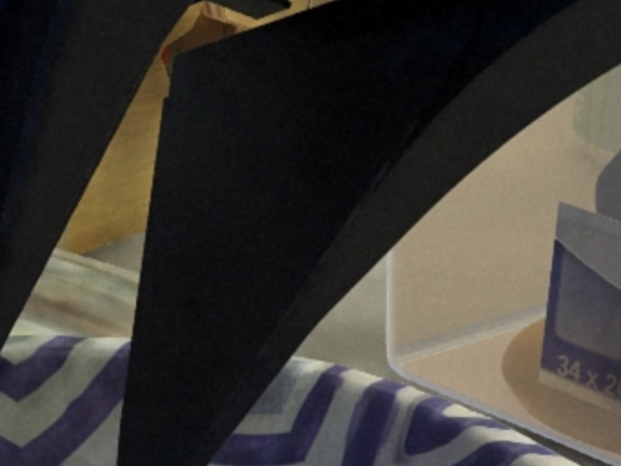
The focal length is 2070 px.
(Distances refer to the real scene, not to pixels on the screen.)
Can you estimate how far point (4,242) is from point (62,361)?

9.9 cm

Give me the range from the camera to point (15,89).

28.2 cm

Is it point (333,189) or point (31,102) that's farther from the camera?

point (333,189)

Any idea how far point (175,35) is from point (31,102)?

29.4 cm

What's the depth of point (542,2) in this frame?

28.6 cm

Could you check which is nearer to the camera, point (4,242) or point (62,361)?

point (4,242)

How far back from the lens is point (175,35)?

55.8 cm

